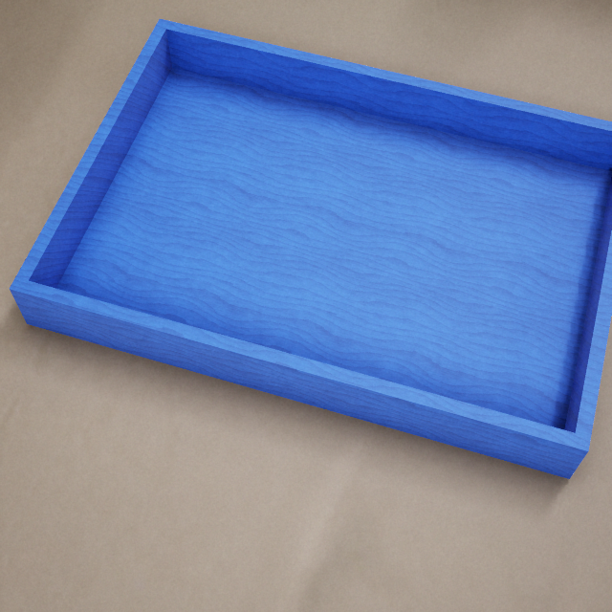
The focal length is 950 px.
Input: What's the distance from my viewpoint to the box at (393, 216)?
Output: 589 mm
Input: What's the distance from my viewpoint to point (362, 516)?
Output: 495 mm
Input: What's the distance from my viewpoint to point (307, 195)?
Output: 597 mm
Input: What's the distance from my viewpoint to point (155, 116)?
Output: 630 mm
Input: What's the distance from my viewpoint to point (70, 388)?
Output: 532 mm
Input: What's the distance from my viewpoint to point (371, 507)?
Output: 498 mm
